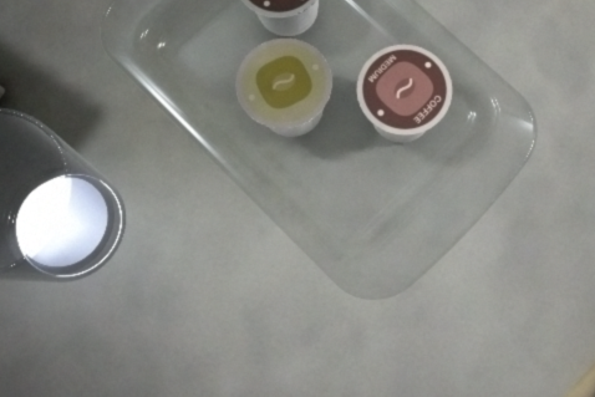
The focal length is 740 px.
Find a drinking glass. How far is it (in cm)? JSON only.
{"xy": [31, 227], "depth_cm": 40.4}
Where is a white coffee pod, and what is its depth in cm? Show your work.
Pixel: (290, 96)
Endpoints: (241, 63), (325, 105)
Size in pixels = sqrt((325 - 241)**2 + (105 - 63)**2) = 94 px
True size ~ 5.1 cm
Distance = focal length * true size / size in pixels = 740 * 5.1 / 94 = 40.1 cm
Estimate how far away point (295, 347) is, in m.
0.402
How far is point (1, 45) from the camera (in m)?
0.444
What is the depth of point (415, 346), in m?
0.404
